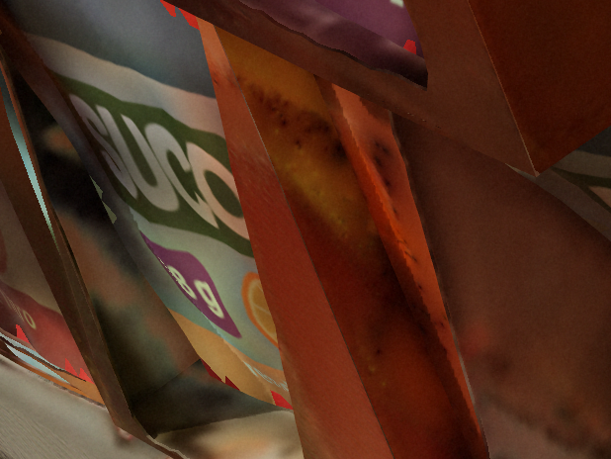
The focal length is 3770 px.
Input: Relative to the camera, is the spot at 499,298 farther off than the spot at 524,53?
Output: Yes
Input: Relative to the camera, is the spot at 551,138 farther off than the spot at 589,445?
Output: No
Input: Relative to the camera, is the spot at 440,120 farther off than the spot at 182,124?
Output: No
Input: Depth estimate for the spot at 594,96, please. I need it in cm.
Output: About 41 centimetres
